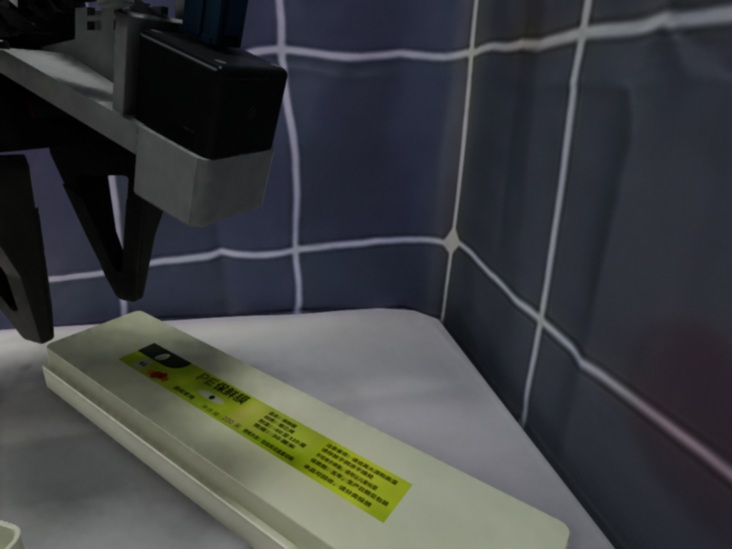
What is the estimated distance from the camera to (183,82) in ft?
0.387

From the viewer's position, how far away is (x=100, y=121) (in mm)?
132

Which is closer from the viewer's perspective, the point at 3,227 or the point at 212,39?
the point at 212,39

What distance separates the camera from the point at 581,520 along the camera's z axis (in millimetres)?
246

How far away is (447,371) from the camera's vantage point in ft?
1.210

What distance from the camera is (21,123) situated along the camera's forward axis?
14.6 cm

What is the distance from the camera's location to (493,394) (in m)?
0.344

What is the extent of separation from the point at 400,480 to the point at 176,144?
181 millimetres

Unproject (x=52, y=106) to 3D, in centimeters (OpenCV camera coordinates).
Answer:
(-10.4, -5.5, 15.3)

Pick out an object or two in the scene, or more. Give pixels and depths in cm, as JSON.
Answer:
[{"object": "long cream lid", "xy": [121, 368], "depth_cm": 30.0}]

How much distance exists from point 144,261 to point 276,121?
0.368 ft

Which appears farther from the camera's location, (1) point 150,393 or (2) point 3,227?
(1) point 150,393

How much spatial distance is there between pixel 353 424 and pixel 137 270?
0.139 meters

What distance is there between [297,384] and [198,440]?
4.25 inches

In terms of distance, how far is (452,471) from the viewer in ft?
0.761

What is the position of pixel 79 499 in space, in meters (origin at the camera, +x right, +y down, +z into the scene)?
(-0.151, 0.119, 0.245)

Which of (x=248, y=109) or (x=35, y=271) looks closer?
(x=248, y=109)

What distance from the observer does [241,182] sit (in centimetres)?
14.0
